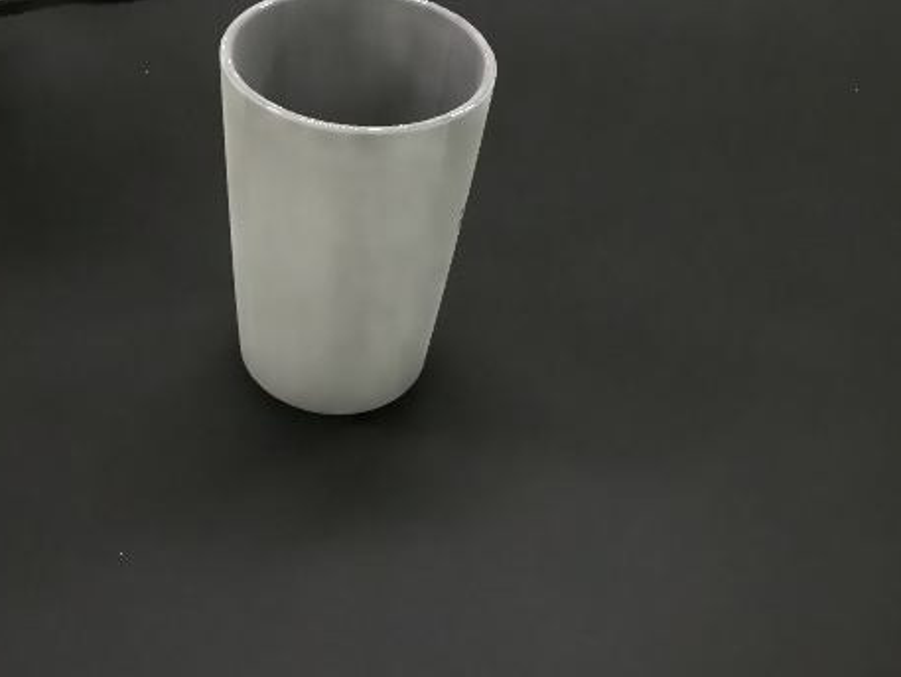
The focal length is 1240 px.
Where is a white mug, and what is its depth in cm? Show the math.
Position in the image: (346, 77)
Opposite edges: (228, 206), (468, 192)
Size in the image = √((468 - 228)² + (206 - 192)²) = 240 px
Real size ≈ 7.7 cm
Distance from the camera = focal length · real size / size in the image = 1240 · 7.7 / 240 = 39.8 cm
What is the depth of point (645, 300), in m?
0.495
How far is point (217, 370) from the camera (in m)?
0.453
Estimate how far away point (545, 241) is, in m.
0.520
